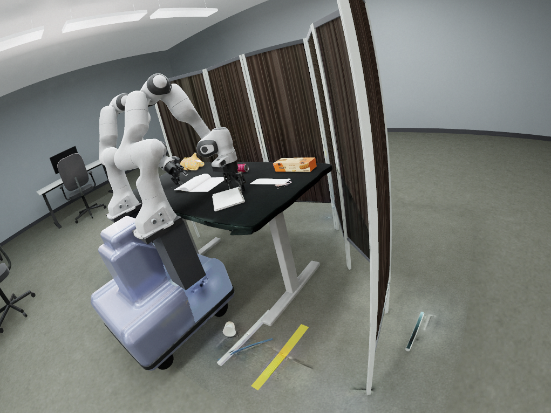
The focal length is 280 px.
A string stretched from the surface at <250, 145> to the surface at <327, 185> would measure 0.7m.
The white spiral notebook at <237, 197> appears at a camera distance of 1.3m.
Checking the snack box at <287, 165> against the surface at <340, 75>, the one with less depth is the surface at <340, 75>.
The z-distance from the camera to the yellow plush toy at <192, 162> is 2.0m.
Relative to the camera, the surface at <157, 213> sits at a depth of 1.2m.
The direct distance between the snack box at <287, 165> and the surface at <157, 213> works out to 0.7m.
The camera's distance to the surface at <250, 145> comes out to 2.3m.
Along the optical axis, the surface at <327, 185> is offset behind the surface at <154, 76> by 1.1m.
